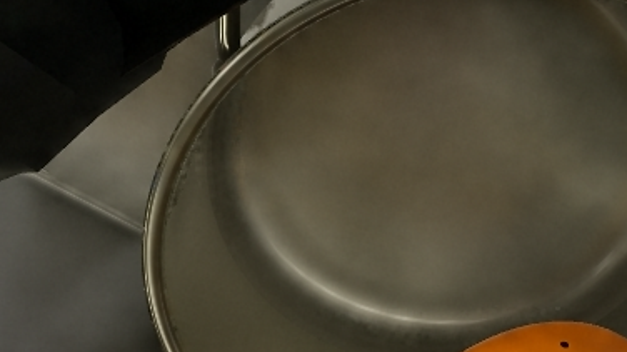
How far off is point [352, 239] from whoever took this picture in inches? Number only.
10.8

Tell me if point [257, 39] is farther away than point [437, 5].
No.

I want to know how far point [409, 7] is from the camera. [inches] Number only.
9.6

Say which is nearer to the lens: point [354, 50] or point [112, 5].
point [112, 5]

What's the camera depth reading for point [619, 57] in inches? Number only.
9.8

Checking: how far is point [257, 39] from point [437, 5] in inches? Number only.
2.8

